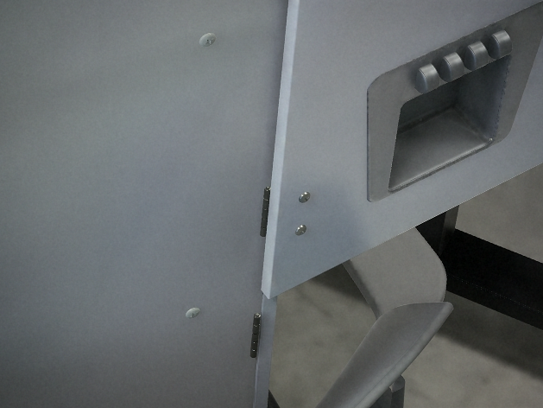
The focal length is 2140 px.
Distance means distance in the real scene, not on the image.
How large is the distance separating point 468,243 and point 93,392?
1002mm

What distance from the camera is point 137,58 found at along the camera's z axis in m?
1.144

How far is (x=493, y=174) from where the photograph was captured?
140.8cm

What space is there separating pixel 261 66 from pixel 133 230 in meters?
0.134

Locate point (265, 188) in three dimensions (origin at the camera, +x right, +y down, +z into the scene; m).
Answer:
(-0.004, -0.009, 1.282)

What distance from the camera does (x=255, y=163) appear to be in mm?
1260

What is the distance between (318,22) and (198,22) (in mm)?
70

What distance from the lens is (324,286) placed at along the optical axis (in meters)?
2.369

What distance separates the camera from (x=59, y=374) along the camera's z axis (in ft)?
4.381

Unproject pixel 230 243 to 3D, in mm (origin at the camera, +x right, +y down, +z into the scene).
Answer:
(-25, 24, 1310)

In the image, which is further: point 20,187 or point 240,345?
point 240,345

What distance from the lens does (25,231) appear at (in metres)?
1.213

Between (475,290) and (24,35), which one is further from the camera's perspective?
(475,290)

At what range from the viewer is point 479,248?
2308 mm

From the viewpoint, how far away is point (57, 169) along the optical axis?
1184 millimetres

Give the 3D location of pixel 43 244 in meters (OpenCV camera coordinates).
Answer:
(-0.131, 0.023, 1.229)

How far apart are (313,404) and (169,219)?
3.367ft

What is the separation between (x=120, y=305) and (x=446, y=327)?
3.532ft

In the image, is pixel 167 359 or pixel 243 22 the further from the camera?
pixel 167 359

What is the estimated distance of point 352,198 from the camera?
1.324 meters

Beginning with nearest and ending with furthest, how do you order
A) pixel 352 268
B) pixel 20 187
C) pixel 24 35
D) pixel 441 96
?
pixel 24 35 < pixel 20 187 < pixel 441 96 < pixel 352 268

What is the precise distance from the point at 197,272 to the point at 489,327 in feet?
3.520

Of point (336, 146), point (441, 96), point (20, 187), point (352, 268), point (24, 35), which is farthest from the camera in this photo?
point (352, 268)
